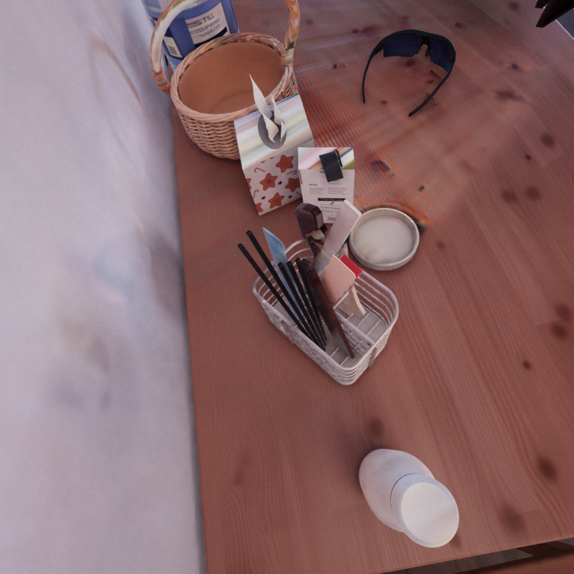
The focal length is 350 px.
Please report the distance between the lens and the sunglasses at <405, 41>. Answer in m. Answer: 0.664 m
Tell me which of the round dish at <394, 231> and the black chopstick at <291, 265> sits nearer to the lens. Answer: the black chopstick
Depth estimate for the surface at <332, 454>, please. Answer in m. Answer: 0.422 m
Report the depth value at the surface at <562, 281>. Answer in m. Answer: 0.466 m
Find the distance between the surface at <102, 138> and the camera. Answer in m. Answer: 0.417 m
Which is closer to where the photo was taken from, the surface at <62, 121> or the surface at <473, 418>? Answer: the surface at <62, 121>
